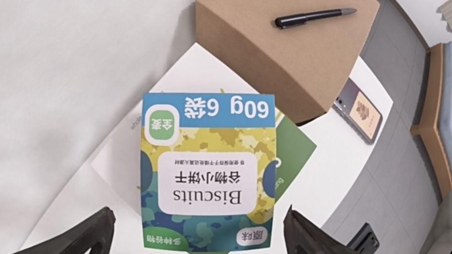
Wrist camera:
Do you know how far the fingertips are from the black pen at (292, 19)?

7.8 inches.

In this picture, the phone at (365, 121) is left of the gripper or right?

Right.

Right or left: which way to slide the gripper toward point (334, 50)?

Right.

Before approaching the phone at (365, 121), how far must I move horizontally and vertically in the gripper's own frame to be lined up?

12.7 inches right, 1.7 inches down.

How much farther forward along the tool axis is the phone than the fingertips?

8.5 inches.

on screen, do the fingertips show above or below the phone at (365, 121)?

Below.

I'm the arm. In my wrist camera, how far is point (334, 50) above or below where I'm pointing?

3.3 inches up.

